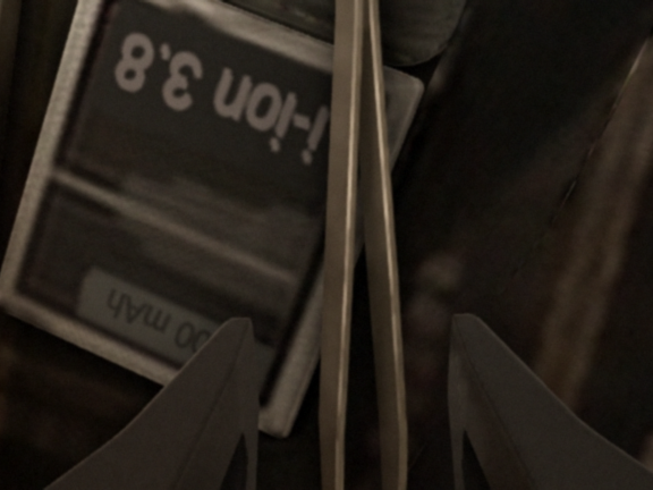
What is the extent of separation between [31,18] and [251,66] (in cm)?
4.0

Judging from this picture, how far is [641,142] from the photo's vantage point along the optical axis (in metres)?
0.127

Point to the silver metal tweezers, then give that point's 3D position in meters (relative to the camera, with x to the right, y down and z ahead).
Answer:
[366, 123], at (0.006, -0.017, 0.125)

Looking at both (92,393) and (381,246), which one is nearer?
(381,246)

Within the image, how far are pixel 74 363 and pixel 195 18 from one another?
0.208 ft

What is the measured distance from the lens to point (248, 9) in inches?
5.27

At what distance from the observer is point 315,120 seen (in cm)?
13.3

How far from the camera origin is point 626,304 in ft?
0.429

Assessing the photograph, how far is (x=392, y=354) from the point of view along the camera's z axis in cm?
12.9

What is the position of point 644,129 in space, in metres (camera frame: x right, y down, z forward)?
(0.046, -0.016, 0.127)

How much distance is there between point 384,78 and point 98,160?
47mm

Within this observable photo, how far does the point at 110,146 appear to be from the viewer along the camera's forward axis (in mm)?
141

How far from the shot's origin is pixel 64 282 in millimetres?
147

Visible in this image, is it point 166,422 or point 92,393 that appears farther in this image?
point 92,393

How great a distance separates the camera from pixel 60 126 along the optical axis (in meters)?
0.142

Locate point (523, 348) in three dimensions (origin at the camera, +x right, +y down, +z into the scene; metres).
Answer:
(0.030, 0.016, 0.135)

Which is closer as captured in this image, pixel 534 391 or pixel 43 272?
pixel 534 391

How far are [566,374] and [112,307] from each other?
0.237 ft
